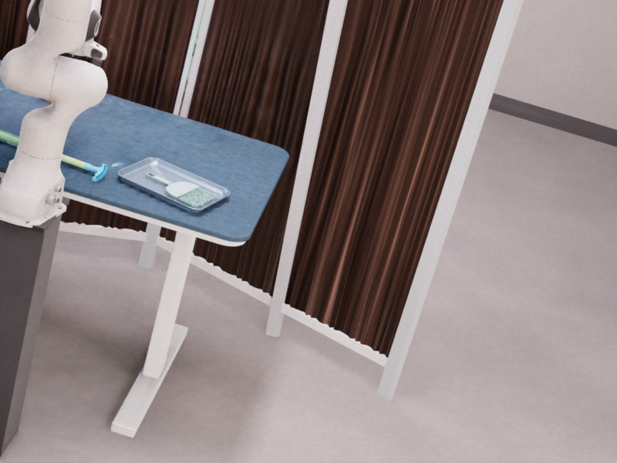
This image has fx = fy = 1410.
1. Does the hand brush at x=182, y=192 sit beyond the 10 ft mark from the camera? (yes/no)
yes
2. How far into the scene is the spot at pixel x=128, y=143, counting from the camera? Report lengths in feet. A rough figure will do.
13 ft
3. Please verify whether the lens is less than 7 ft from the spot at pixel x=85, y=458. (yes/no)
no
